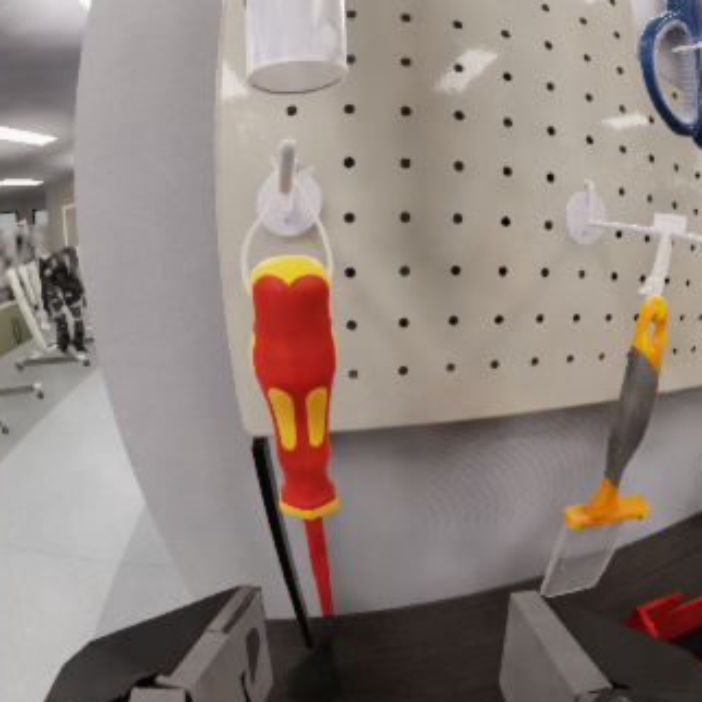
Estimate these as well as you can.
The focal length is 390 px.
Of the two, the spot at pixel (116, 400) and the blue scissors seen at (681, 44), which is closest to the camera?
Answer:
The blue scissors seen at (681, 44)
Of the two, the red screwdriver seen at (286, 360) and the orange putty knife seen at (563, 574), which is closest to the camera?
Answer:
The red screwdriver
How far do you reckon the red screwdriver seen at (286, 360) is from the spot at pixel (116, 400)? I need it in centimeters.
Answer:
21.0 cm
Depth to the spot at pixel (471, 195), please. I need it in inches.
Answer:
7.6 in
